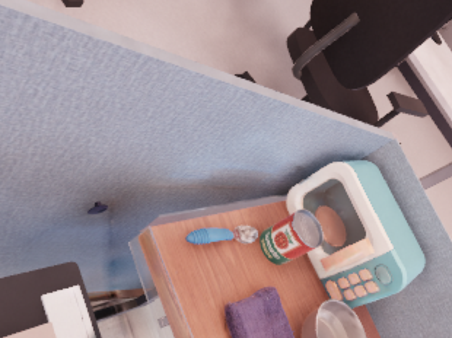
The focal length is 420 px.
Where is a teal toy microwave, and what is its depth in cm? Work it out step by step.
Pixel: (368, 216)
Edge pixels: (322, 167), (387, 297)
Apparent size = sqrt((387 - 322)^2 + (297 - 167)^2) = 145 px
Real size ≈ 23.4 cm
Depth = focal length * real size / apparent size = 420 * 23.4 / 145 = 67.8 cm
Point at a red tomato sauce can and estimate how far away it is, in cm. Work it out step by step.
Pixel: (295, 238)
Edge pixels: (262, 251), (319, 223)
Apparent size = sqrt((319 - 262)^2 + (251 - 223)^2) = 64 px
Real size ≈ 10.2 cm
Depth = focal length * real size / apparent size = 420 * 10.2 / 64 = 66.9 cm
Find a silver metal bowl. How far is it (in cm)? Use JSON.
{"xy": [325, 329], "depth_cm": 70.0}
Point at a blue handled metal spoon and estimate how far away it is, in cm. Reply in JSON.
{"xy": [209, 235], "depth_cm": 60.4}
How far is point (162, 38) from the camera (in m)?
1.940
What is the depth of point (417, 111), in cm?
163.6
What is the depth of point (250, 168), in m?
0.708
